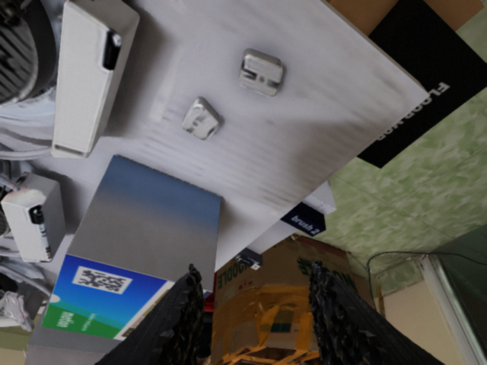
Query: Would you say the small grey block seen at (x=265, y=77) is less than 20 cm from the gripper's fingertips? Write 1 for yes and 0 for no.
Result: 1
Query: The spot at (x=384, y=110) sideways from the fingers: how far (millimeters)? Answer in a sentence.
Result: The TCP must translate sideways to align with the spot at (x=384, y=110), by 75 mm to the right.
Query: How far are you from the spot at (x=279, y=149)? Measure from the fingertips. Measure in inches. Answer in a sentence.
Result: The separation between the fingertips and the spot at (x=279, y=149) measures 4.3 in.
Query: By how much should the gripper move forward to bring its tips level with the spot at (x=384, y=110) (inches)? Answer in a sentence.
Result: In the pointing direction, the distance still to close between the jaws and the spot at (x=384, y=110) is 3.9 in.
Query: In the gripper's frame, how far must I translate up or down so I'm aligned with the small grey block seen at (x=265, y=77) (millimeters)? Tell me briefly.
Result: It's 50 mm up in the gripper's frame.
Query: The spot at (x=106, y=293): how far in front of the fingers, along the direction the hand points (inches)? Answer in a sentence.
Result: Measured along the approach axis, the fingertips are short of the spot at (x=106, y=293) by 2.2 in.
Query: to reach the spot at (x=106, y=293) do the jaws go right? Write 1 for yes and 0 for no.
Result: 0
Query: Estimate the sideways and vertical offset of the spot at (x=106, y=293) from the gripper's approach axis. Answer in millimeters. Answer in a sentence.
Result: The gripper should go 83 mm to the left and 65 mm down.
